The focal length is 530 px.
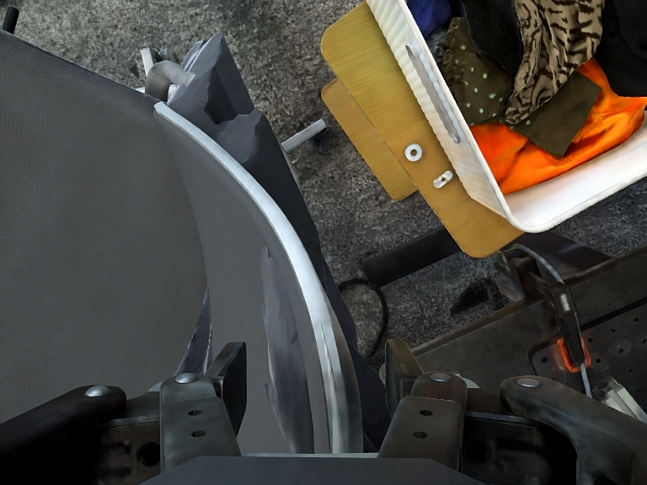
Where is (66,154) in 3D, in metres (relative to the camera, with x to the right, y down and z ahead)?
(-0.257, -0.088, 0.533)

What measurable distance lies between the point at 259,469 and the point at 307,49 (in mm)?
1275

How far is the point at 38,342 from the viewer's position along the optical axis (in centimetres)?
57.7

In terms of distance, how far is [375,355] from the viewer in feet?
4.503

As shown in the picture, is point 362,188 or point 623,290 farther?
point 362,188

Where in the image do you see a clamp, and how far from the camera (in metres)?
(524, 281), 0.598 metres

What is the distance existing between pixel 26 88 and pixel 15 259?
0.176m

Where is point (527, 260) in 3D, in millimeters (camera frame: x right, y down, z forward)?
(227, 20, 594)

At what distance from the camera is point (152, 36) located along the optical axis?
1.225m

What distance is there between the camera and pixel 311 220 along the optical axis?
23.9cm

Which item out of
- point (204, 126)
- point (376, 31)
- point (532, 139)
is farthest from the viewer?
point (376, 31)

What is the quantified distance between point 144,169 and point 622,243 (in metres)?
1.194

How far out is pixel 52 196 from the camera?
54.4cm

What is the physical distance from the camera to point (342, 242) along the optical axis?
131.4 centimetres

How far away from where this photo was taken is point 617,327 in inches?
21.84

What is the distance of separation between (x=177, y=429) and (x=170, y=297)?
1.647ft

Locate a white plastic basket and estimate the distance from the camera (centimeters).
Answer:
[578,184], 49.2 centimeters

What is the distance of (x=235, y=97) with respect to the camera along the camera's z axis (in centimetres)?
31.3

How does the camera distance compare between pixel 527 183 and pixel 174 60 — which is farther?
pixel 174 60
